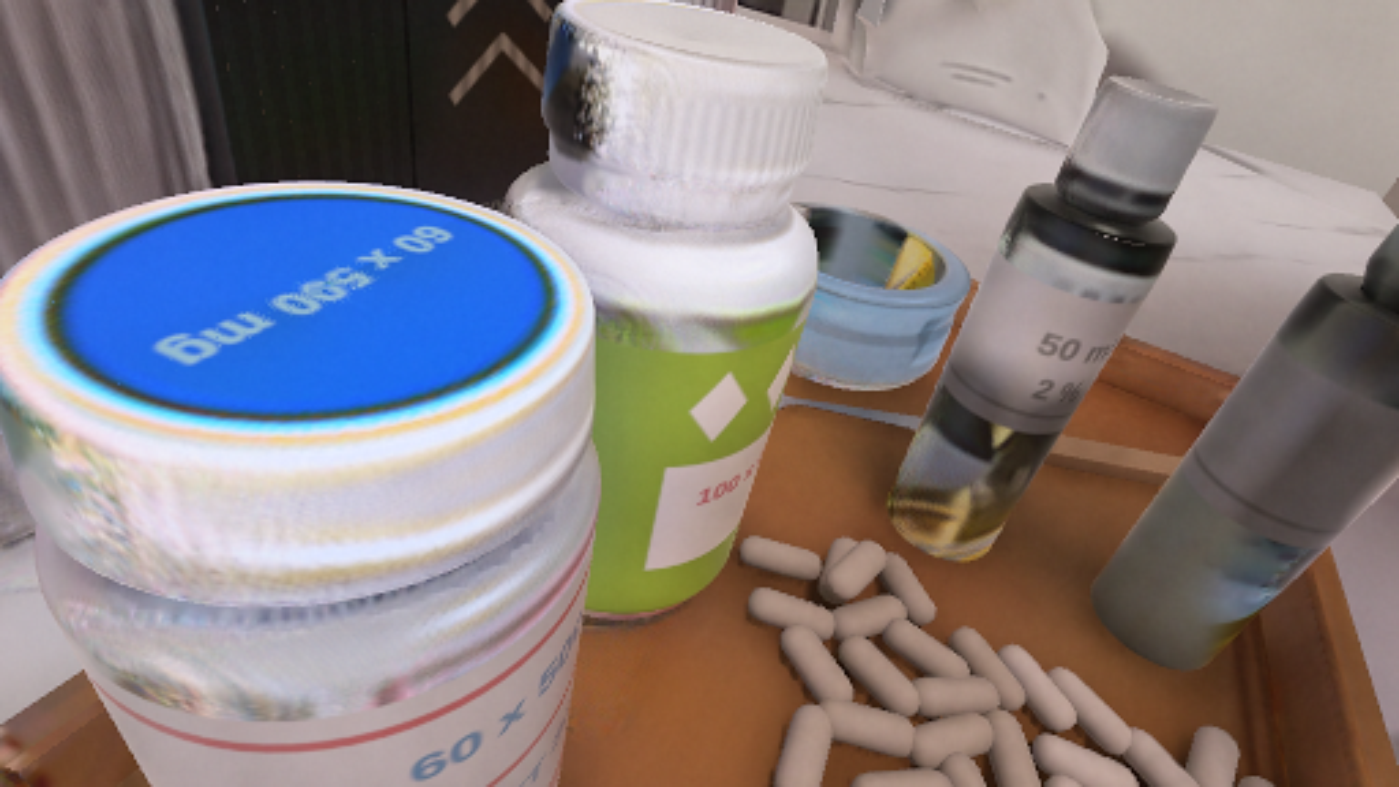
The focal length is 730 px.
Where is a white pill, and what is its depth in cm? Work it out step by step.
Location: (801, 643)
Endpoints: (789, 626), (838, 699)
Size in pixels = √((838 - 789)² + (699 - 626)²) = 88 px
True size ≈ 1.7 cm
Distance = focal length × true size / size in pixels = 730 × 1.7 / 88 = 14.1 cm
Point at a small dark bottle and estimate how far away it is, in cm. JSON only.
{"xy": [1058, 247], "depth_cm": 13.3}
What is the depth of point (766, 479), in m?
0.191
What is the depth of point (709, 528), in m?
0.135
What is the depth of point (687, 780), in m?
0.125
